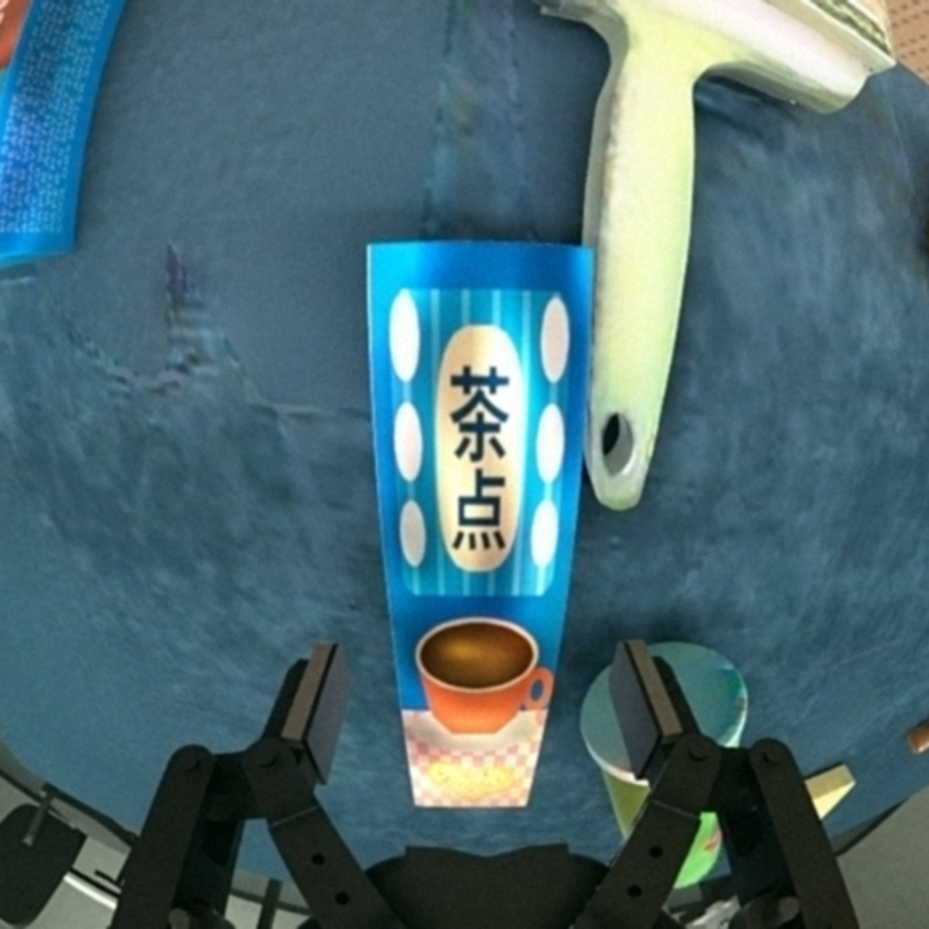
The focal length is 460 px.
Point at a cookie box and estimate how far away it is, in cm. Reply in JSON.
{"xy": [484, 336], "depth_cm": 10.1}
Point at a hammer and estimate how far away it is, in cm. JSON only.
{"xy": [915, 734], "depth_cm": 26.2}
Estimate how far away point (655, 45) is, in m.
0.08
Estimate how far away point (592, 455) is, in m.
0.14
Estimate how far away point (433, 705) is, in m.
0.14
